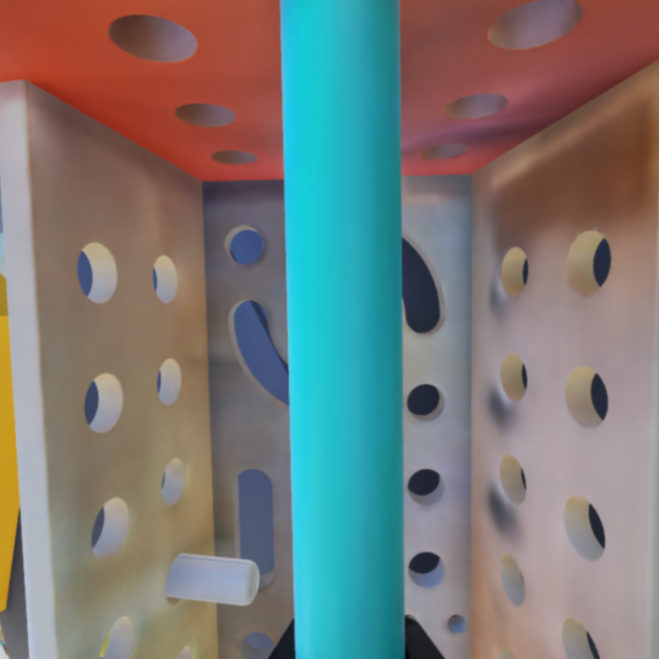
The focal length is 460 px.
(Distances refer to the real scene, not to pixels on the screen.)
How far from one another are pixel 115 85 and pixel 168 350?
0.08 m

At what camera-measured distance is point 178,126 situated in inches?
5.01

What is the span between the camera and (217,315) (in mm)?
187

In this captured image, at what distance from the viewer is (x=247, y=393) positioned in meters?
0.19

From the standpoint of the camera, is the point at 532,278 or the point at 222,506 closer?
the point at 532,278

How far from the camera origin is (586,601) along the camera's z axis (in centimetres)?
12.3

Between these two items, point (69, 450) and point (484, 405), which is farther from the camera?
point (484, 405)

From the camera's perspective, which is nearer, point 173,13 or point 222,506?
point 173,13

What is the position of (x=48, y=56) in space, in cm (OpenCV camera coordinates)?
(-5.5, -5.3, 9.0)

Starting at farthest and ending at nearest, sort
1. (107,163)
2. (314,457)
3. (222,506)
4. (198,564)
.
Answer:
(222,506) > (198,564) > (107,163) > (314,457)

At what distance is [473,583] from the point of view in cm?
18.8

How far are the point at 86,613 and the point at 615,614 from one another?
0.429 feet

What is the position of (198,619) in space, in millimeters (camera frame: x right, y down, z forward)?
(-50, 111, 176)

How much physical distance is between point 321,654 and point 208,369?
14.0 cm

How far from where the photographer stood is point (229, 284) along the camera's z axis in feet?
0.61

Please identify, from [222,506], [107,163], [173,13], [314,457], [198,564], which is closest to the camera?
[314,457]

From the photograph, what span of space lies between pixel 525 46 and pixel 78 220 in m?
0.11

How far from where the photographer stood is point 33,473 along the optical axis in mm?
104

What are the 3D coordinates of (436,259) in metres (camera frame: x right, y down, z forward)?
(0.042, -0.028, 0.184)

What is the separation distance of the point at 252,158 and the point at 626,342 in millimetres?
125

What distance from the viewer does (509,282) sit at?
162 millimetres

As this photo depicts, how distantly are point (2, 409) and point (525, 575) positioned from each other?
18.95 inches

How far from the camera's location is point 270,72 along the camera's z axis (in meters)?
0.10
